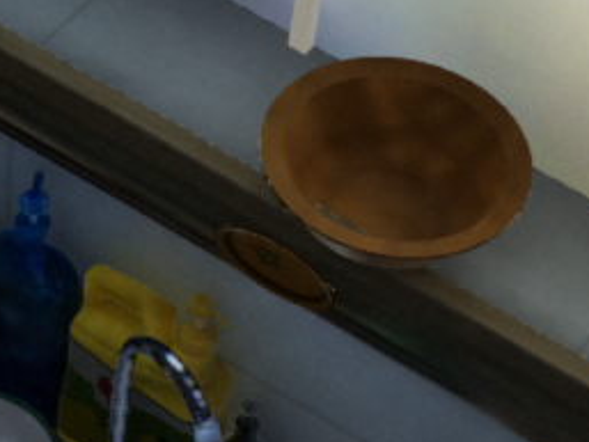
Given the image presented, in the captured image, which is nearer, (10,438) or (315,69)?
(315,69)

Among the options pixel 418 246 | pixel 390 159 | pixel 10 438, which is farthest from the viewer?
pixel 10 438

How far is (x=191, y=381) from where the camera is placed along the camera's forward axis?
8.394 feet

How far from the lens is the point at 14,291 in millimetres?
2748

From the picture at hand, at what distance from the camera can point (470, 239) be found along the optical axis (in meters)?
2.484

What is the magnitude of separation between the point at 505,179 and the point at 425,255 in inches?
5.11

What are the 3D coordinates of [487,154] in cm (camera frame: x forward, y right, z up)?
(258.9, 17.4, 6.0)

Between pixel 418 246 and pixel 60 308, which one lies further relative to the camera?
pixel 60 308

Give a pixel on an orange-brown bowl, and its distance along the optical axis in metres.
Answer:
(441, 138), 2.625 metres

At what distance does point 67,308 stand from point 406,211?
0.367m

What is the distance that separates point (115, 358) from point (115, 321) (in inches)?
1.57

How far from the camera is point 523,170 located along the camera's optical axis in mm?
2547

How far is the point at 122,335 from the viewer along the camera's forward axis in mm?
2735

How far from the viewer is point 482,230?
249.4 centimetres

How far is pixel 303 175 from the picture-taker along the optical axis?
101.87 inches

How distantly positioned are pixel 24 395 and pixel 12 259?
16.4 cm

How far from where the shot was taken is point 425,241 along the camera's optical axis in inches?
97.59

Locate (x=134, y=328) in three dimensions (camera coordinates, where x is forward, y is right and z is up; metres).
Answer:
(2.743, -0.154, -0.103)
